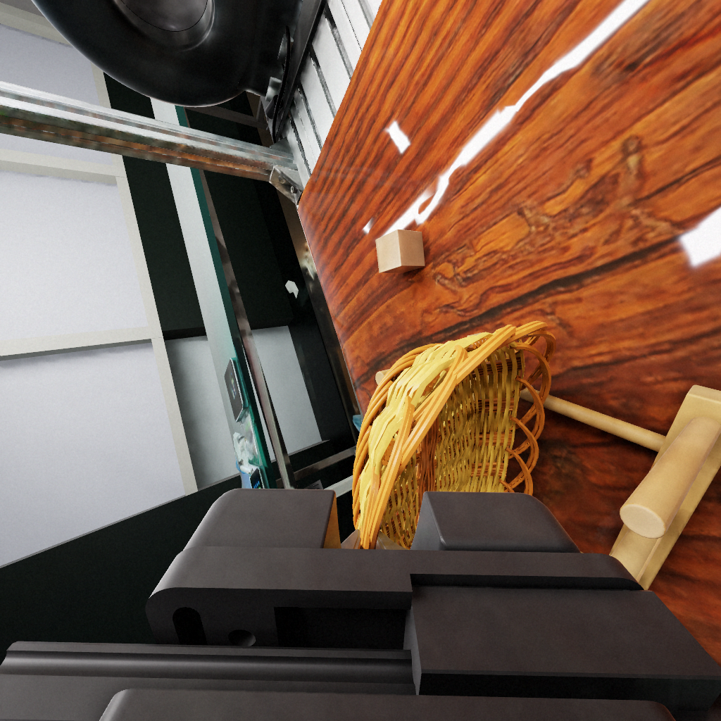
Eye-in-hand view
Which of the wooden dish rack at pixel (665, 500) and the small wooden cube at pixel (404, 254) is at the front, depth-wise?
wooden dish rack
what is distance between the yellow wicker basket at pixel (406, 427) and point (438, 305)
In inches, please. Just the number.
6.8
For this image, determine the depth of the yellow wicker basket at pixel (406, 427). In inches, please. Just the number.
4.0
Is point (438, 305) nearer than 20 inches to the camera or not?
Yes
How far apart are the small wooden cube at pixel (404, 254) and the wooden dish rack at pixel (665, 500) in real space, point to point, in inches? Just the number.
8.3
